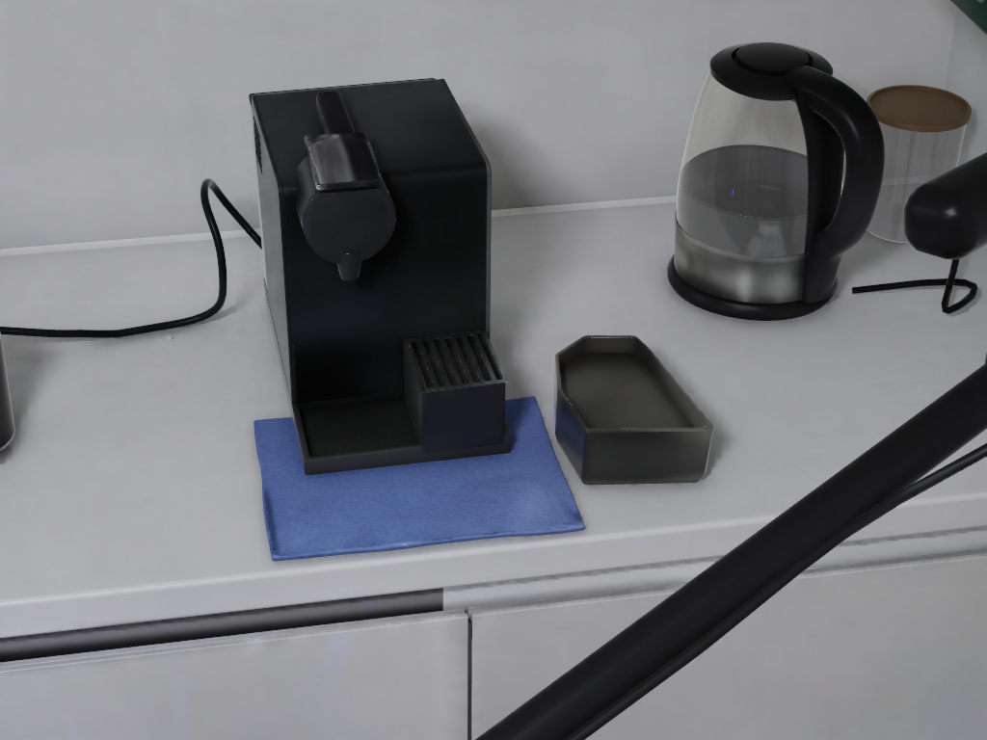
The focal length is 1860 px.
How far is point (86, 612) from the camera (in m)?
1.44
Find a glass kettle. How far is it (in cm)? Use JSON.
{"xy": [731, 228], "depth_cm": 175.3}
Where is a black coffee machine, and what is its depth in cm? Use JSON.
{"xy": [409, 155], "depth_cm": 154.9}
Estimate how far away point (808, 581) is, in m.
1.57
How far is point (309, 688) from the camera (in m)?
1.52
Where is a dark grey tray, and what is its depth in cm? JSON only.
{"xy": [617, 412], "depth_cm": 157.6}
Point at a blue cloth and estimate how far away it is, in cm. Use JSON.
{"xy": [486, 488], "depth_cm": 154.2}
